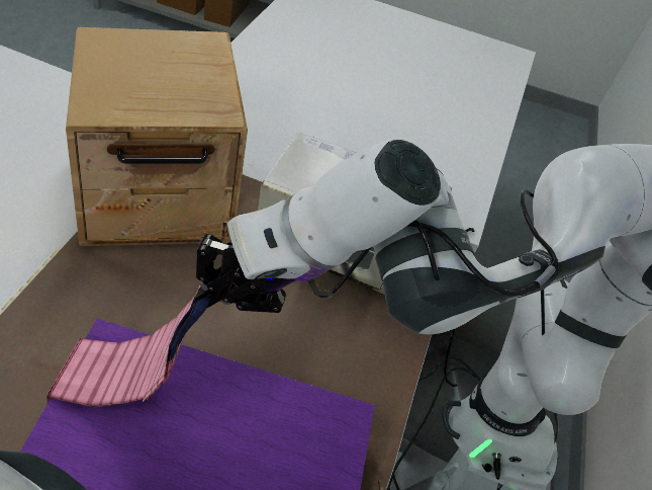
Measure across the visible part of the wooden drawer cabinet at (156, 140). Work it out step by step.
Real span ≈ 46.7 cm
Edge pixels: (156, 30), (156, 245)
Span in the image = 245 - 30 = 215 px
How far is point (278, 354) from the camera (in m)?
1.288
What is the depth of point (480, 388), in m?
1.272
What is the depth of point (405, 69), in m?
2.097
